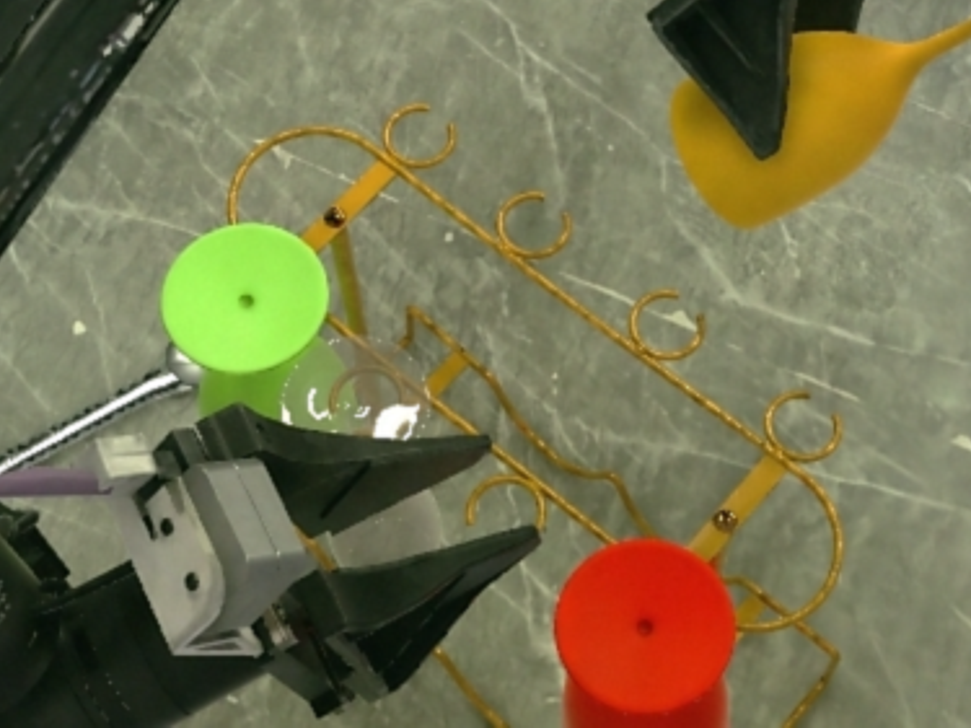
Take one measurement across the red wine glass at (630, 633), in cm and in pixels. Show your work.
Physical span ≈ 7.5 cm
Edges: (554, 633), (734, 633)
Span in pixels = 734 - 554 = 180 px
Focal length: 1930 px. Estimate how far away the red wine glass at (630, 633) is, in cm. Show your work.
Distance from the camera = focal length * physical span / span in pixels = 1930 * 7.5 / 180 = 80.4 cm
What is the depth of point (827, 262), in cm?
127.4
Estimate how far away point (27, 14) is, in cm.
134.8
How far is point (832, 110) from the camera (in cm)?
89.1
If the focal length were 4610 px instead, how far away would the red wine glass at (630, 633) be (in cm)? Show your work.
Distance from the camera = focal length * physical span / span in pixels = 4610 * 7.5 / 180 = 192.1 cm
